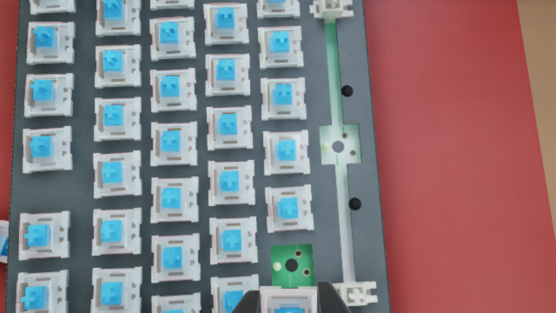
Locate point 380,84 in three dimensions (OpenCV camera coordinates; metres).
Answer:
(0.041, -0.028, 0.180)

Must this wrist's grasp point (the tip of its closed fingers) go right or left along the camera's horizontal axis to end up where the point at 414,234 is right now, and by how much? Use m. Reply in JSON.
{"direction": "right", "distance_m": 0.048}

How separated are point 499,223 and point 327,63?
87 mm

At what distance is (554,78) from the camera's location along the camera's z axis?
180 millimetres

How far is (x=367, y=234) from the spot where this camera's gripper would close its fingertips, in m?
0.052

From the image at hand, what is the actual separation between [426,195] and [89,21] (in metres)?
0.139

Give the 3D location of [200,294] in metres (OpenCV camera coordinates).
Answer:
(-0.025, 0.045, 0.148)

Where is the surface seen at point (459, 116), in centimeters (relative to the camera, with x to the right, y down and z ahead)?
(7.0, -1.5, 17.8)

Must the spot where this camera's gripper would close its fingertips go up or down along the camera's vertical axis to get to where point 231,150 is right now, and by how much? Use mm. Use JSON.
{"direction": "up", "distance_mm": 38}

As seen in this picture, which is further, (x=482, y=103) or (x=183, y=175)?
(x=482, y=103)

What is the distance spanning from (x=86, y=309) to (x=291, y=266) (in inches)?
2.67

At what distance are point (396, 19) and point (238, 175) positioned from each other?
9.4 centimetres

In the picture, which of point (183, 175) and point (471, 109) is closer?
point (183, 175)

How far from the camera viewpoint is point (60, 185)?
15.4 cm

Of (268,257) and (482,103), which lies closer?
(268,257)

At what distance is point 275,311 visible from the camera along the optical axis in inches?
4.27

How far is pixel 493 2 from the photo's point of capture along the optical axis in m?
0.186

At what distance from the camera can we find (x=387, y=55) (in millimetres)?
182

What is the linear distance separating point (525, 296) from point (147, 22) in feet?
0.553

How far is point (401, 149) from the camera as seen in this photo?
176 millimetres

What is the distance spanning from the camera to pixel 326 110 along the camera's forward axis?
0.527 ft

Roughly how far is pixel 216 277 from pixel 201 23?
3.50 inches

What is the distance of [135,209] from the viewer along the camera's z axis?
151 millimetres

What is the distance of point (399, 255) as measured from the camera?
0.169 m

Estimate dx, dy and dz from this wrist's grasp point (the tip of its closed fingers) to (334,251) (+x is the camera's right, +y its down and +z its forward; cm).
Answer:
(1.6, -0.4, 4.1)
